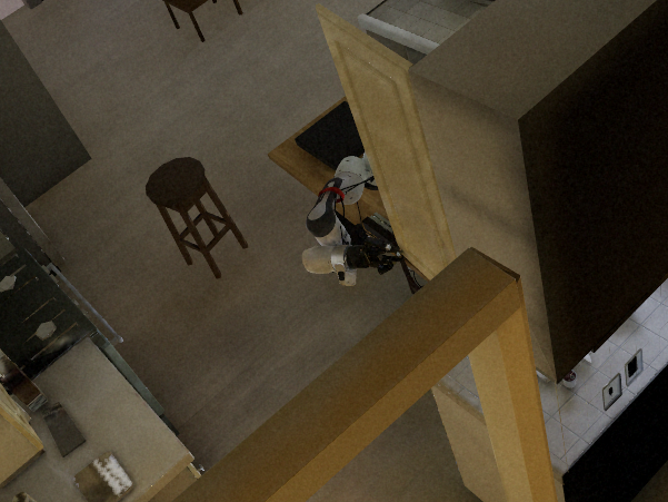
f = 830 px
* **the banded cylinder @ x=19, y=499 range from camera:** 277 cm
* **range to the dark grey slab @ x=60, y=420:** 313 cm
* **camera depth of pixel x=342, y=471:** 373 cm
